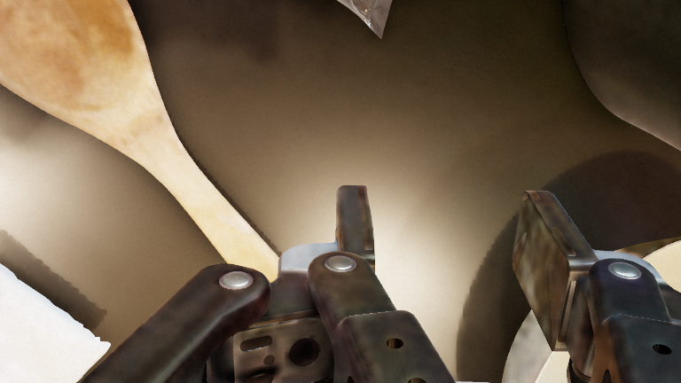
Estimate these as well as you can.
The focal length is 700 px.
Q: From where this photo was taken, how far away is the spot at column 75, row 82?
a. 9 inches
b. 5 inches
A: a
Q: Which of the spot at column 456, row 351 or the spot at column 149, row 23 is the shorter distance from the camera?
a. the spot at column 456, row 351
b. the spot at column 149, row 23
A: b
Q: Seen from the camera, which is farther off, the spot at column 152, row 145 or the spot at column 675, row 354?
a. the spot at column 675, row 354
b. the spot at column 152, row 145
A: b
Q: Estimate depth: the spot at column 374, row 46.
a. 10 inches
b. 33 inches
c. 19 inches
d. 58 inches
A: a
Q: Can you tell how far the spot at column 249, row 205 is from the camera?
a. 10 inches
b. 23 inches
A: a
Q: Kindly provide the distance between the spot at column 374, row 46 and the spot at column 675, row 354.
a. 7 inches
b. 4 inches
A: a
